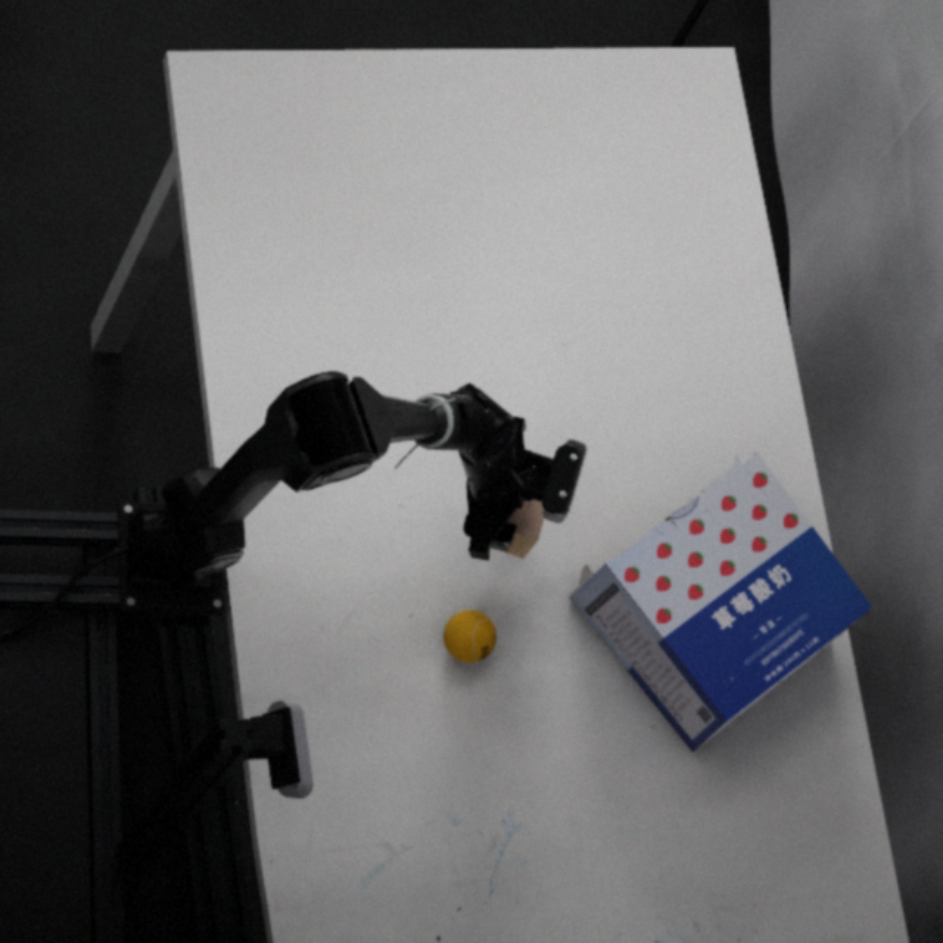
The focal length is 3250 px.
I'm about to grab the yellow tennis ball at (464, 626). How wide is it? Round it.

Roughly 6 centimetres

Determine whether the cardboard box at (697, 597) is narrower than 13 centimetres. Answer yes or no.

No

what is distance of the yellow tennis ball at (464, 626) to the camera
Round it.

Roughly 351 centimetres

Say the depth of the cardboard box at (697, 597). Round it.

Roughly 352 centimetres

